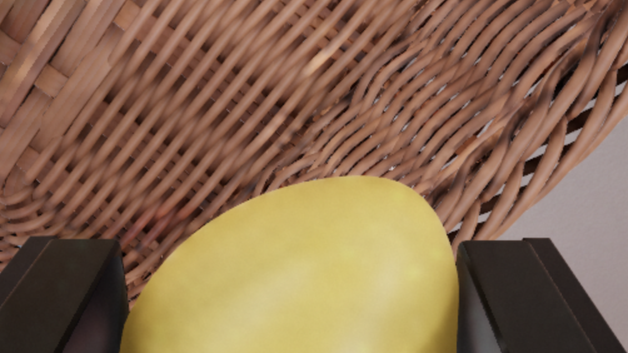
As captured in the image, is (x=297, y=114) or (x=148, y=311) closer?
(x=148, y=311)

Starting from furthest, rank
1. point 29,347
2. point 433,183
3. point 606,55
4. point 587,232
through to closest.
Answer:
point 587,232, point 433,183, point 606,55, point 29,347

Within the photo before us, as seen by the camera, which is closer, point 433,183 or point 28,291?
point 28,291

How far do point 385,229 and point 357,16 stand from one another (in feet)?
0.37

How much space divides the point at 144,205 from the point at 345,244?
0.14m

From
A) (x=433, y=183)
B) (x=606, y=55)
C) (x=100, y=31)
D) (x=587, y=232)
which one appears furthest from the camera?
(x=587, y=232)

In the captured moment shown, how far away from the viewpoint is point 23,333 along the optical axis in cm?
8.4

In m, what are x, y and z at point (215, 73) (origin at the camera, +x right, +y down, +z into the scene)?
(-0.029, -0.030, 0.194)

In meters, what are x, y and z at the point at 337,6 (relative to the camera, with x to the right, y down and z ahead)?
(0.007, -0.049, 0.188)

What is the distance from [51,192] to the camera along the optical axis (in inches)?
8.28

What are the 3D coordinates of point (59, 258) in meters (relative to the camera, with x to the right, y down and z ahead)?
(-0.039, 0.013, 0.101)

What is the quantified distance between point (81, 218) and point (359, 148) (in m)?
0.09

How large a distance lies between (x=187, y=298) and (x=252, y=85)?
0.379ft

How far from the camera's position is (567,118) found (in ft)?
0.47

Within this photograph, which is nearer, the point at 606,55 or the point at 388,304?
the point at 388,304

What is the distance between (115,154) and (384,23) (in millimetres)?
93

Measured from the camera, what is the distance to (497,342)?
85 mm

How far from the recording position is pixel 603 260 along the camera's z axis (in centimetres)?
27.6

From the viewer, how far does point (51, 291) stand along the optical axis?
9.3 centimetres

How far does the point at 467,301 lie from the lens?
0.10 m

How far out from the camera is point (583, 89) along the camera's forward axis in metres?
0.14

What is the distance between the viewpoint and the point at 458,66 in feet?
0.57
